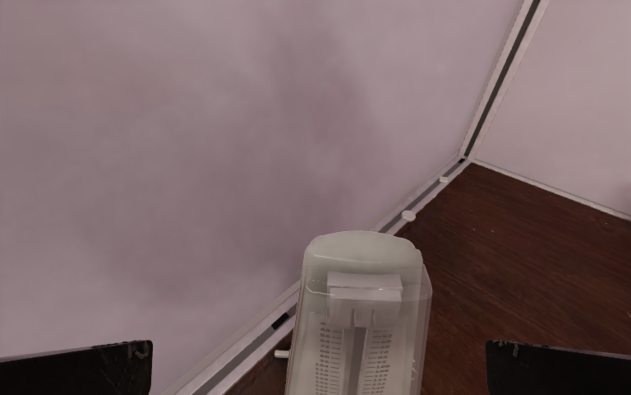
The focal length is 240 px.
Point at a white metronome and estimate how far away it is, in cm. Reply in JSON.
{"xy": [343, 241], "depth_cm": 9.5}
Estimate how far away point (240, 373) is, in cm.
22.7
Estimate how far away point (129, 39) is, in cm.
8.9
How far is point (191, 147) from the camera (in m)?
0.123
